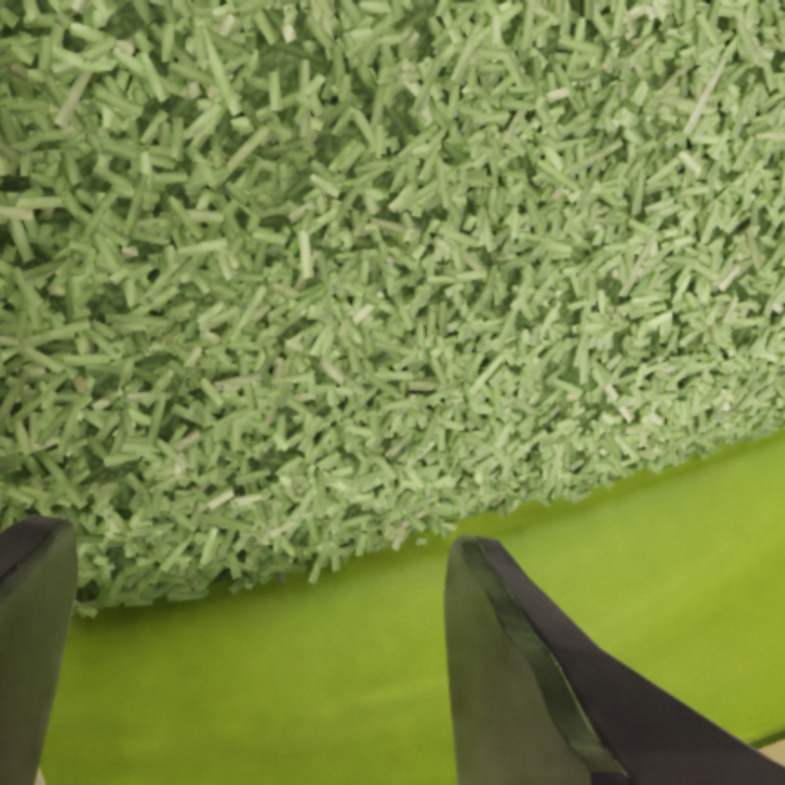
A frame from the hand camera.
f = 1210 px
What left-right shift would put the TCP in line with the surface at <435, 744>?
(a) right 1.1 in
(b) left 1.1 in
a
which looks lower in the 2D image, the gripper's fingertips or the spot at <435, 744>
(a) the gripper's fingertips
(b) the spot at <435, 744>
b
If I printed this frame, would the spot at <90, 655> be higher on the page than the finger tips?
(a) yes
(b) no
b
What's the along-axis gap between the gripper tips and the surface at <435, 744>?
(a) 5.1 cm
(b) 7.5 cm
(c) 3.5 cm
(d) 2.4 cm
c
